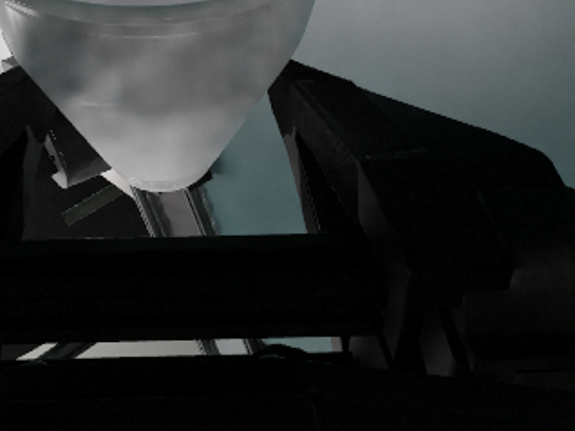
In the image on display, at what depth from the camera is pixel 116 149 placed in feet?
0.45

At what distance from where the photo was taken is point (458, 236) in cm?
8.0

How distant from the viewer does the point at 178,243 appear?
8.7 cm

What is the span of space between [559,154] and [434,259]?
0.715 feet

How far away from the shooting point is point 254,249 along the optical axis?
88 mm

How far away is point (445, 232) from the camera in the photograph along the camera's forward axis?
0.264 ft

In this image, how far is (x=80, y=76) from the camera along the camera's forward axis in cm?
10.7

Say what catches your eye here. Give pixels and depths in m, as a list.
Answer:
- white cup (169, 57): 0.102 m

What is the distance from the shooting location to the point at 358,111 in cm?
10.9

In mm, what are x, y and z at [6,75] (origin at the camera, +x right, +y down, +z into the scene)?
(-63, -31, 130)

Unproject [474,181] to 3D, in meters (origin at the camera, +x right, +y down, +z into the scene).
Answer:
(0.023, -0.005, 0.087)

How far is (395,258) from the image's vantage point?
0.267ft
